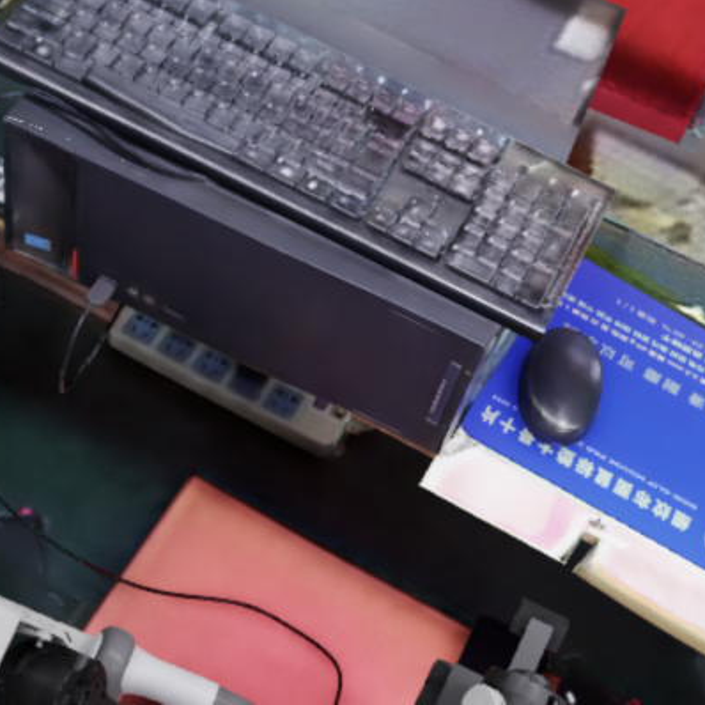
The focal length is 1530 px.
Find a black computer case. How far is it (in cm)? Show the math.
Position in the image: (365, 342)
Opposite edges: (3, 162), (469, 394)
Apparent size = √((469 - 3)² + (394 - 162)²) = 521 px
Real size ≈ 37.7 cm
Distance from the camera = focal length · real size / apparent size = 1530 · 37.7 / 521 = 110.7 cm
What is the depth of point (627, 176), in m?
3.008
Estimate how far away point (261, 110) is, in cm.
109.5
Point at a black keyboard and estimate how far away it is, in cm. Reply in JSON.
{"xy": [162, 75], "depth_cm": 109.1}
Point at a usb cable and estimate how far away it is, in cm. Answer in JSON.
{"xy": [98, 289], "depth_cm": 115.1}
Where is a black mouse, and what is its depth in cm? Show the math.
Position in the image: (562, 385)
Opposite edges: (519, 380), (601, 393)
Apparent size = √((601 - 519)² + (393 - 380)²) = 83 px
Real size ≈ 6.7 cm
Distance from the camera = focal length · real size / apparent size = 1530 · 6.7 / 83 = 123.5 cm
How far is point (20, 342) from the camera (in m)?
1.612
